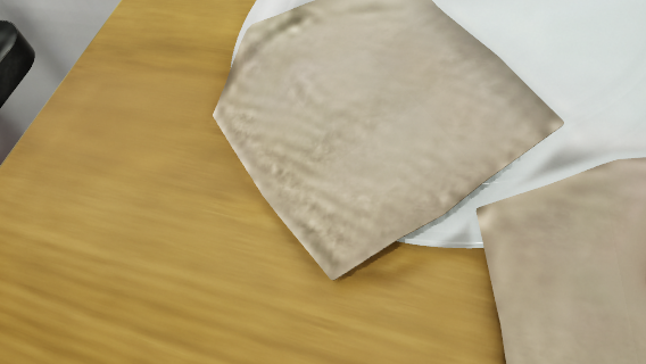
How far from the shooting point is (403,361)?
0.598 ft

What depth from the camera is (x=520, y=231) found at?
0.19m

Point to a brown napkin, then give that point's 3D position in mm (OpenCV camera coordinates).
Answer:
[341,74], at (6, -38, 228)

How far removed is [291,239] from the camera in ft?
0.70

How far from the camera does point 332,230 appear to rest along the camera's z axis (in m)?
0.20

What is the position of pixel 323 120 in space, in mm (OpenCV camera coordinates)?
(0, -21, 222)

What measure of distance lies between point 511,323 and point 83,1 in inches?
22.83

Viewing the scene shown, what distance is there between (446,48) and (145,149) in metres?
0.12

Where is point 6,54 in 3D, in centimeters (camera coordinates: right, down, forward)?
(-15.3, -6.2, 30.7)

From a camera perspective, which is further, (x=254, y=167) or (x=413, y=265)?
(x=254, y=167)

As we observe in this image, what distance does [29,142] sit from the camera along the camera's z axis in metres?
0.27

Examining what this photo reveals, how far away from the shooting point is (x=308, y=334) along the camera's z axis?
0.19 m

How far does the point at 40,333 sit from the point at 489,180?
0.16m

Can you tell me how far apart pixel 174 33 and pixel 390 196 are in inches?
5.71

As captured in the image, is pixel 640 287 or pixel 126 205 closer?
pixel 640 287

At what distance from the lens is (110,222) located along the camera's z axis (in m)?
0.23

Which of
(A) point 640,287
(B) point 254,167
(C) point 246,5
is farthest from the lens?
(C) point 246,5

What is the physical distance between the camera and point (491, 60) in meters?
0.21
